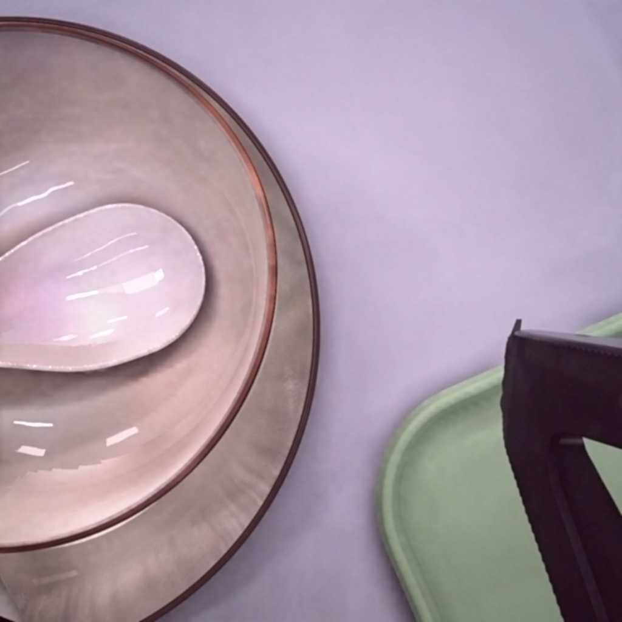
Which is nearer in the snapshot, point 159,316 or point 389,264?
point 159,316

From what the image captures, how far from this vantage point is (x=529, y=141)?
0.710 ft

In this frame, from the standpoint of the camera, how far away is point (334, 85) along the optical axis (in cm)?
22.1

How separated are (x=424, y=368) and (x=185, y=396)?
75 mm

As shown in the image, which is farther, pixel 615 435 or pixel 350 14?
pixel 350 14

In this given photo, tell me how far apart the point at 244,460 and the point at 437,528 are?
0.06 m

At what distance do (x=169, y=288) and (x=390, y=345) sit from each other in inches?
2.79

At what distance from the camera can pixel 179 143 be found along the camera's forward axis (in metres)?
0.18

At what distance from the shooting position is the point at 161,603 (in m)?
0.18

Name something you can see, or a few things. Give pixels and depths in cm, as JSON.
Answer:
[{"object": "white soup spoon", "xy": [91, 297], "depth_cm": 19.0}]

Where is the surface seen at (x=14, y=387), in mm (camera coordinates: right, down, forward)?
(-85, 22, 191)

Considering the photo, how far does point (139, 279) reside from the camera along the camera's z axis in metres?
0.19

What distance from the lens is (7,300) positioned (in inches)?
6.96

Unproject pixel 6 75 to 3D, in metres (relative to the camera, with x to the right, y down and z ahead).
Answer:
(-0.076, -0.059, 0.166)

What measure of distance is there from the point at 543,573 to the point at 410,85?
0.16m

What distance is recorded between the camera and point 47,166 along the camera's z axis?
0.19m

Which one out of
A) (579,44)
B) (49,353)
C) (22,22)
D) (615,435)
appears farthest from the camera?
(579,44)

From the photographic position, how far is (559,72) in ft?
0.72
